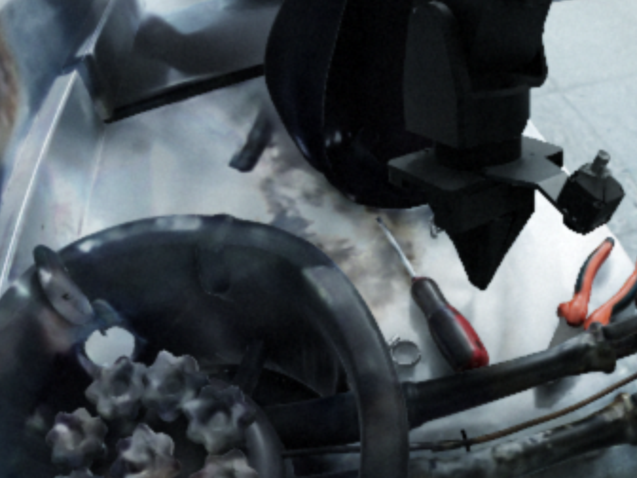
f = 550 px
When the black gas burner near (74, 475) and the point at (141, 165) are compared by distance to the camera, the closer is the black gas burner near (74, 475).
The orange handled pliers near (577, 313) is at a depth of 0.419 m.
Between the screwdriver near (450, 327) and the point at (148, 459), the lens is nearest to the point at (148, 459).
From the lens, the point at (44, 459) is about 0.393 m away.
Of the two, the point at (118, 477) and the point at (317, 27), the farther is the point at (317, 27).
